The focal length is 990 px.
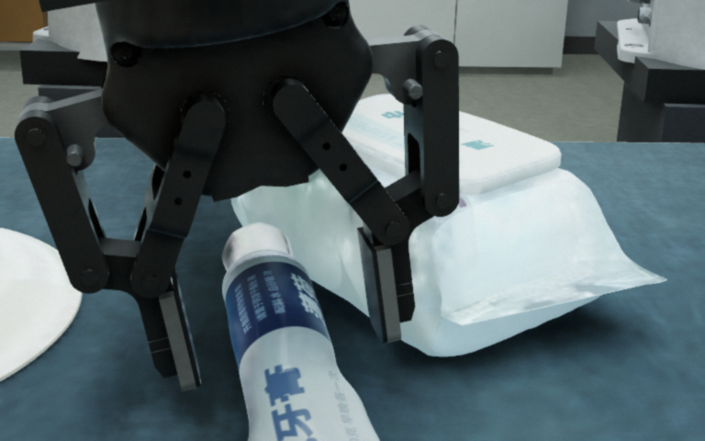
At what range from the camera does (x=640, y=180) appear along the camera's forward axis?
2.005 ft

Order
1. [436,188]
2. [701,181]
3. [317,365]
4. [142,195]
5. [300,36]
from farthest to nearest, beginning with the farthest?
[701,181], [142,195], [317,365], [436,188], [300,36]

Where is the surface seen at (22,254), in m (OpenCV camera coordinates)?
(-0.152, 0.015, 0.457)

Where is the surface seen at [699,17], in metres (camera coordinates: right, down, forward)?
(0.275, -0.160, 0.783)

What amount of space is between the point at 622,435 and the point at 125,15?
22.3 centimetres

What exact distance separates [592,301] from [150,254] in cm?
22.6

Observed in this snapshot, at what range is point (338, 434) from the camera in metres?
0.32

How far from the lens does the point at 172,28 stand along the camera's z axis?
0.27 m

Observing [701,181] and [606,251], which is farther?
[701,181]

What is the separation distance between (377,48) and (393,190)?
5.1cm

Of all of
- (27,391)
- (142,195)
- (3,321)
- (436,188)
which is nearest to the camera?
(436,188)

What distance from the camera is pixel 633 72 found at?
827 mm

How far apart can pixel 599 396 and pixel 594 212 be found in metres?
0.08

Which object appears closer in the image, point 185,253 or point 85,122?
point 85,122

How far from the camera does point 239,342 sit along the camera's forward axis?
0.36 metres

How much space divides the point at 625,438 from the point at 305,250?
0.16 m

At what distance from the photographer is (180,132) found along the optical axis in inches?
11.50

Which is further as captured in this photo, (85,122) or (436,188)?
(436,188)

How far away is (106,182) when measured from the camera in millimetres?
586

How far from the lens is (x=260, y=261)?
40.6 centimetres

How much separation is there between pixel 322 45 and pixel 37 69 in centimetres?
55.7

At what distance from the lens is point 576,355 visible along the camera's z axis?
16.05 inches

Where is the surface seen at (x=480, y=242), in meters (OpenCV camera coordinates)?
(0.050, 0.008, 0.383)
